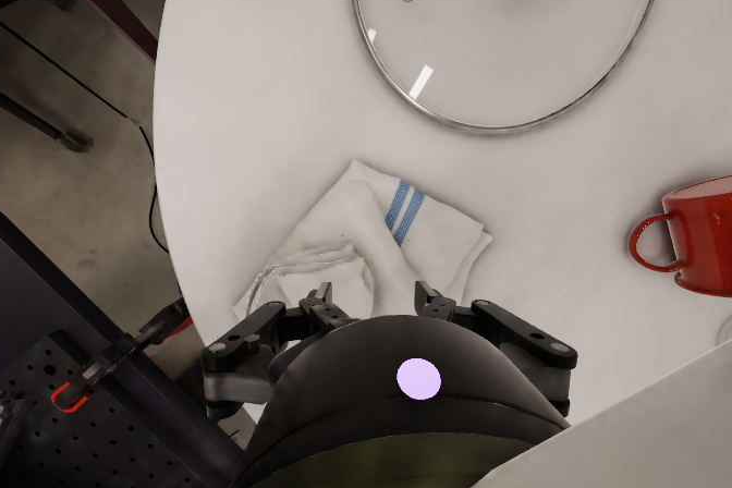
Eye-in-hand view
To point right at the red mug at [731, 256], I need to shift 27.3 cm right and 2.4 cm up.
Point [147, 373] sits 24.8 cm from the gripper's fingertips.
In gripper coordinates, the offset from the fingertips to point [424, 271] is 5.1 cm right, 0.1 cm up and 5.6 cm forward.
The side of the gripper that point [613, 101] is on is the right.
Ignoring sideways offset, the red mug is ahead of the fingertips along the gripper's pointing direction by 1.1 cm.
